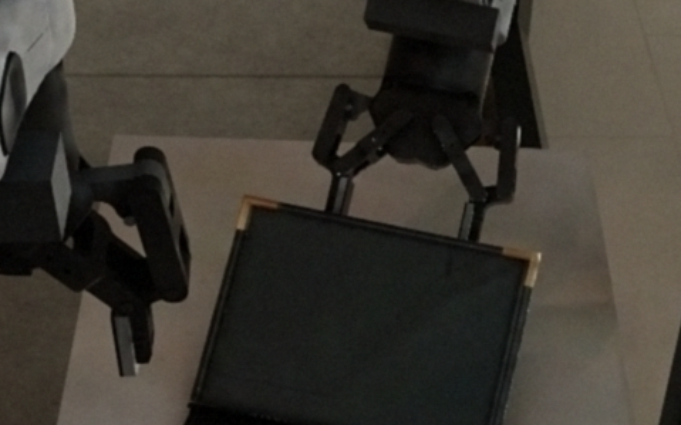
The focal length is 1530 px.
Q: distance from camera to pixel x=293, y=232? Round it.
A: 43 inches.
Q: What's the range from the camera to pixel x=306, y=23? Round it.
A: 109 inches.
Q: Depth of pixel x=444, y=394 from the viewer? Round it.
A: 41 inches.
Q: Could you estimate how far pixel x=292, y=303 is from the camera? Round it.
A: 42 inches.
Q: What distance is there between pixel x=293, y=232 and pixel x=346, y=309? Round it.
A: 3 inches.
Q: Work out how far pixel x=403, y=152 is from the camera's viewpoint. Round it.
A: 43 inches.
